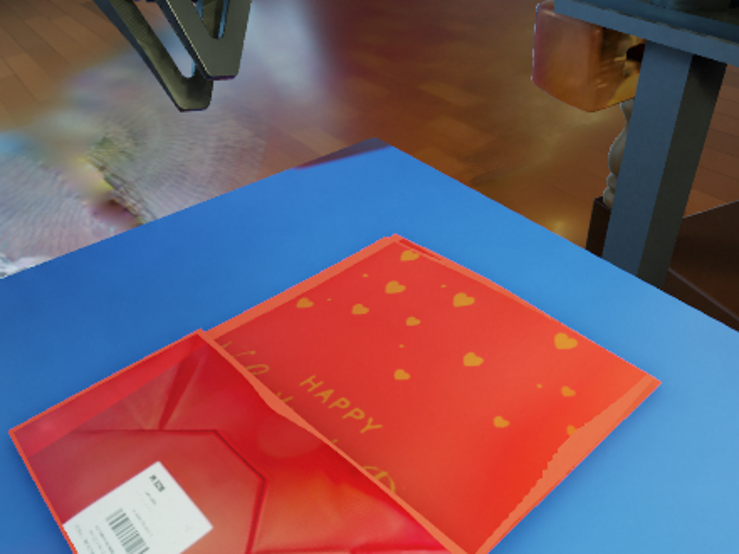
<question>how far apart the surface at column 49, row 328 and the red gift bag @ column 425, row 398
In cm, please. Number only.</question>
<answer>21.8</answer>
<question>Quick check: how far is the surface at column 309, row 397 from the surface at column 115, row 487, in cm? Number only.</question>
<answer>8.8</answer>
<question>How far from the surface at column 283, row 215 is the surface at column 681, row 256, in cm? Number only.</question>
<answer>55.3</answer>
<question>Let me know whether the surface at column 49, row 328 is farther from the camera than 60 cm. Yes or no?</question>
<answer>no</answer>
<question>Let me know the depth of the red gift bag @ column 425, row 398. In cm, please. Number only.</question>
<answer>28.1</answer>
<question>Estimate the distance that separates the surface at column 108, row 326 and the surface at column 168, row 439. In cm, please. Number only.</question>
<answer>11.0</answer>
